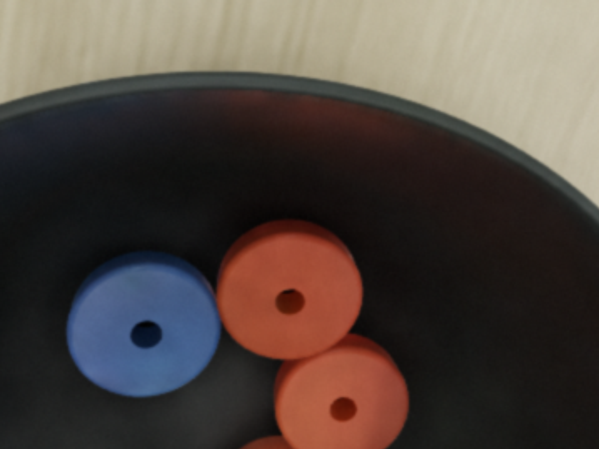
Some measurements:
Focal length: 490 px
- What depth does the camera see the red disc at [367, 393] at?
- 13.3 centimetres
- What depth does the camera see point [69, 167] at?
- 9.1 centimetres
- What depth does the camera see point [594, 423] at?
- 10.8 centimetres
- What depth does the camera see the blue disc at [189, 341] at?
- 12.0 centimetres
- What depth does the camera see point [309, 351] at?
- 12.7 centimetres
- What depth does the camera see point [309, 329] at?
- 12.4 centimetres
